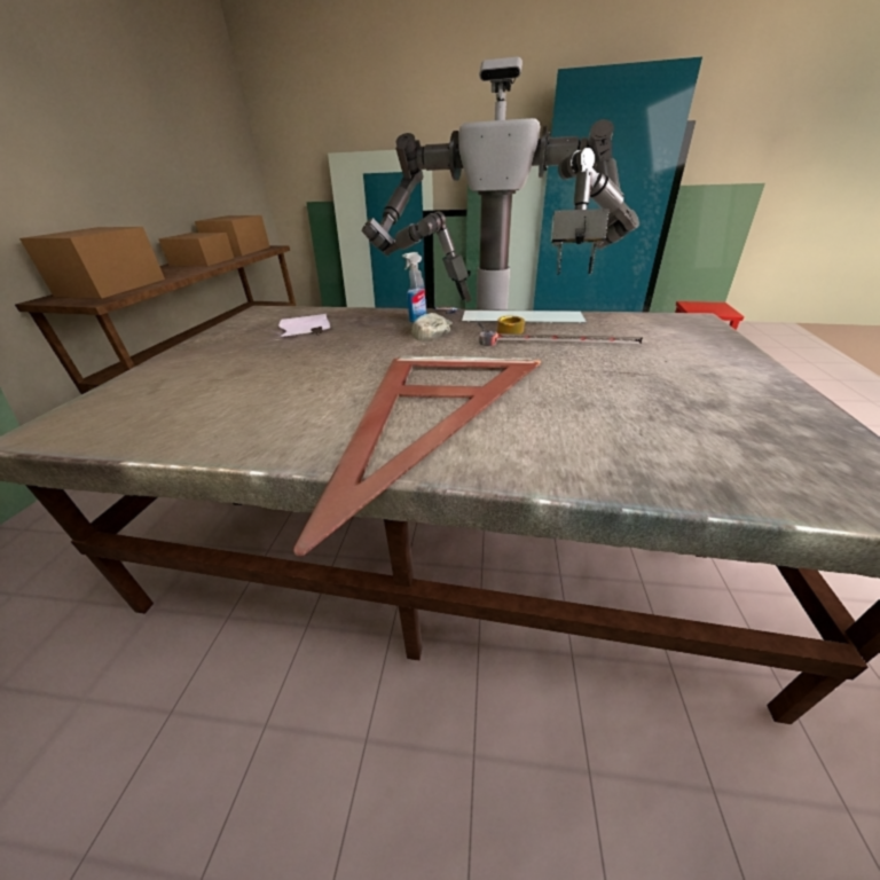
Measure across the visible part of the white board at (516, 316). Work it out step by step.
Actual span ≈ 50.7 cm
Edge pixels: (462, 316), (583, 316)
Apparent span = 583 − 462 = 121 px
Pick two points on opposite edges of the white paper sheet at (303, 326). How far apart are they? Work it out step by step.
Actual span ≈ 18.7 cm
Edge pixels: (284, 329), (329, 323)
Apparent span = √((329 − 284)² + (329 − 323)²) = 45 px
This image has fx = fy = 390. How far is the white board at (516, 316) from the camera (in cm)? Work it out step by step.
Depth = focal length × actual span / apparent span = 390 × 50.7 / 121 = 163.4 cm
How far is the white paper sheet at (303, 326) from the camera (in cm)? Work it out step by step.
Depth = focal length × actual span / apparent span = 390 × 18.7 / 45 = 162.1 cm
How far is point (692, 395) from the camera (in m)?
1.068
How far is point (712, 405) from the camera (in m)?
1.025
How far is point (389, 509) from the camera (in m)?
0.839
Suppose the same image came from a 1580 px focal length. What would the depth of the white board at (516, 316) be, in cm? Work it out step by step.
Depth = focal length × actual span / apparent span = 1580 × 50.7 / 121 = 662.0 cm
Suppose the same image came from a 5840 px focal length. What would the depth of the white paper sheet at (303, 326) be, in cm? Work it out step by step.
Depth = focal length × actual span / apparent span = 5840 × 18.7 / 45 = 2426.8 cm
